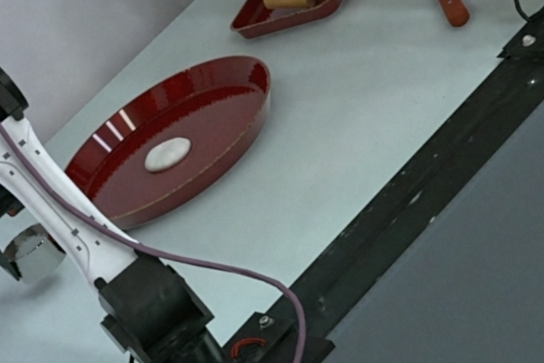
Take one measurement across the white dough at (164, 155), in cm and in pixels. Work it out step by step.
Real size ~ 6.1 cm
Opposite edges: (145, 165), (189, 143)
Apparent size = sqrt((189 - 145)**2 + (165 - 143)**2) = 49 px
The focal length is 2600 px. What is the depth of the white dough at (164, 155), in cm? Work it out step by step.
Distance = focal length * real size / apparent size = 2600 * 6.1 / 49 = 323.7 cm
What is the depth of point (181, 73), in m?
3.208
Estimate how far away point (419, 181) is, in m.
2.703
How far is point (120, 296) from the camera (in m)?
2.508
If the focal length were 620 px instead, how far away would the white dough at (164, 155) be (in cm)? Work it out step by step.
Distance = focal length * real size / apparent size = 620 * 6.1 / 49 = 77.2 cm
